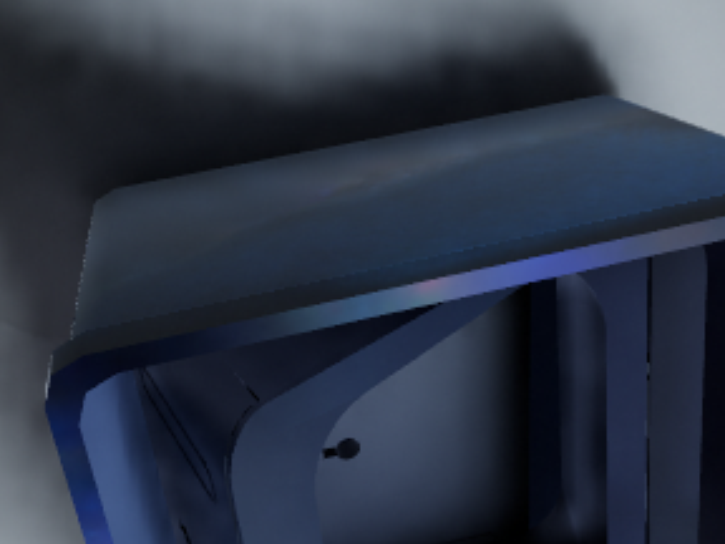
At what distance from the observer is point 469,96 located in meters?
0.245

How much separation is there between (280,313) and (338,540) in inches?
5.72

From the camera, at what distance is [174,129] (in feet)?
0.752

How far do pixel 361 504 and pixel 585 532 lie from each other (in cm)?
6.3

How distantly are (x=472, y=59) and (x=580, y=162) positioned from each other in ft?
0.163

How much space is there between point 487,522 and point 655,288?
122 millimetres

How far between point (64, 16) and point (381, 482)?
15.3cm

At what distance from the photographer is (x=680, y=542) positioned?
0.216 m

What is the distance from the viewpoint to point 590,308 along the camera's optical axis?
0.716 ft

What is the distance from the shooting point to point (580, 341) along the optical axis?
0.236 meters

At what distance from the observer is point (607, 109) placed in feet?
0.788

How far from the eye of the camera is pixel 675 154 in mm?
204

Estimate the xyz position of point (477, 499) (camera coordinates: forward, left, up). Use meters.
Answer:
(0.286, -0.034, -0.068)

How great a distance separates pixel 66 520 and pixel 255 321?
0.486ft

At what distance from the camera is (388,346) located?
19.5 centimetres

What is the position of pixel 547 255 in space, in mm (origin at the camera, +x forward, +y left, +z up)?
(162, -31, 3)

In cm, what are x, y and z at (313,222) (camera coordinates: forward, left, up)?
(19.3, 1.0, 1.0)

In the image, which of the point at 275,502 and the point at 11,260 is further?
the point at 11,260

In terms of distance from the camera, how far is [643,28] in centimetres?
25.0
